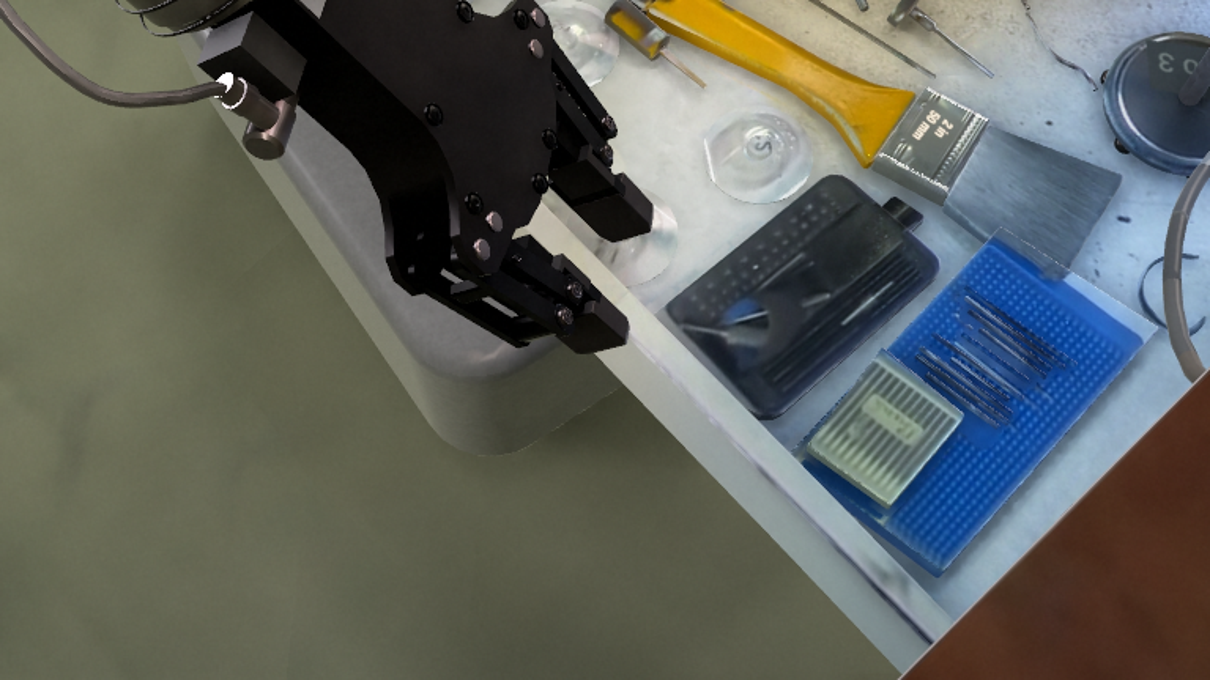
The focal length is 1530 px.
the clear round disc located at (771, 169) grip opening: 0.05 m
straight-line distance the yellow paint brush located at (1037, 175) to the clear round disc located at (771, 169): 0.12 m
